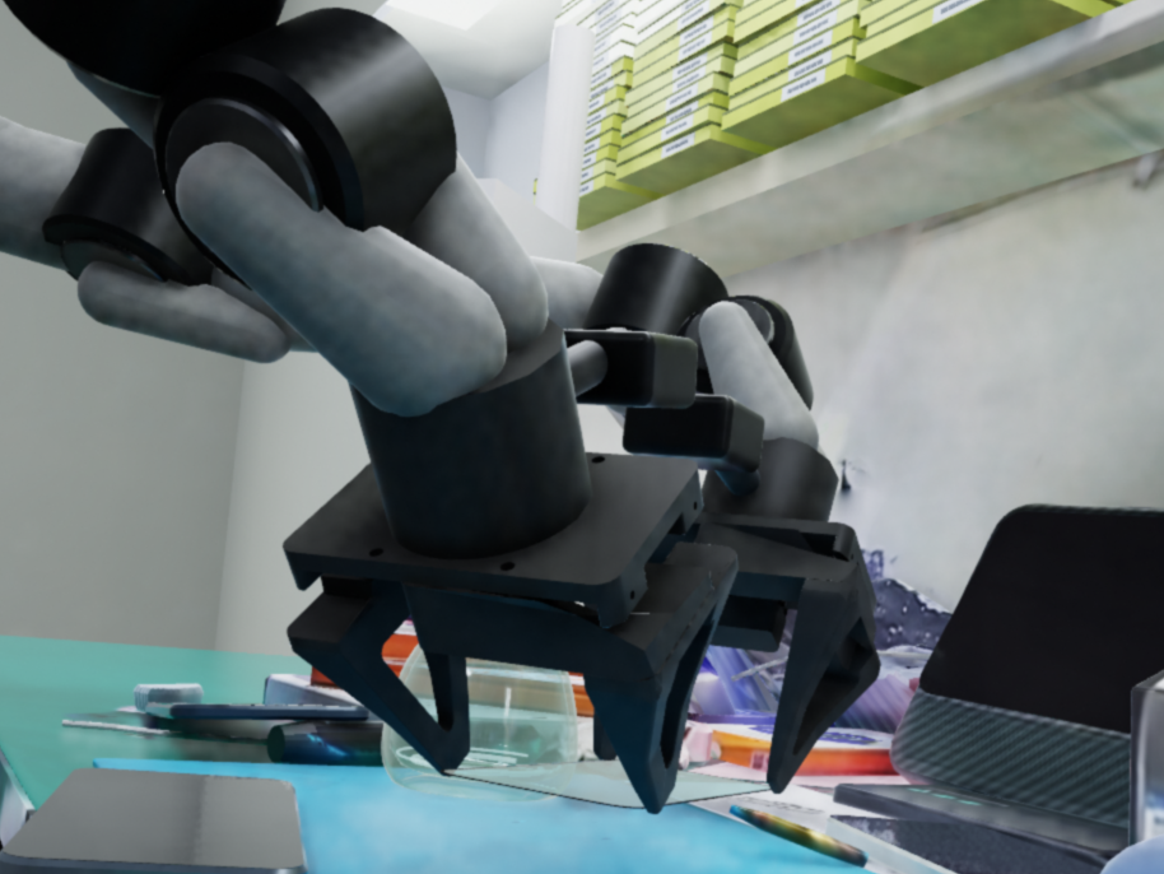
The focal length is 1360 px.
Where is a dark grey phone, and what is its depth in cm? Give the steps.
Pixel: (99, 823)
Edges: (21, 827), (303, 839)
Size in the image = √((303 − 21)² + (839 − 827)²) = 282 px
Real size ≈ 7.2 cm
Depth = focal length × real size / size in the image = 1360 × 7.2 / 282 = 34.7 cm
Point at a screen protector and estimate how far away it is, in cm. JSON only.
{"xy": [599, 784], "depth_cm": 45.7}
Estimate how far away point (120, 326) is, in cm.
71.2
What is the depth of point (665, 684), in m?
0.350
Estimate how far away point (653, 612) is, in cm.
36.0
